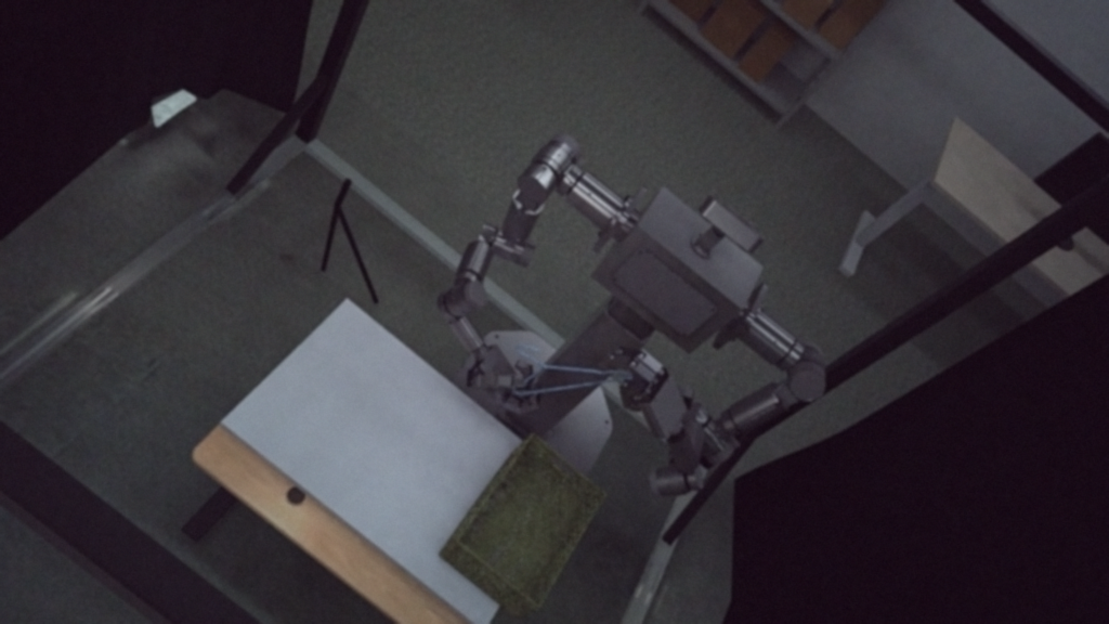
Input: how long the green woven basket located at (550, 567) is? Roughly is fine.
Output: 0.4 metres
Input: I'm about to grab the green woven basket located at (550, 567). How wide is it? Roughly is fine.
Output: 0.3 metres
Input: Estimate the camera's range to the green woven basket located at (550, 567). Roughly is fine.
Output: 2.3 metres
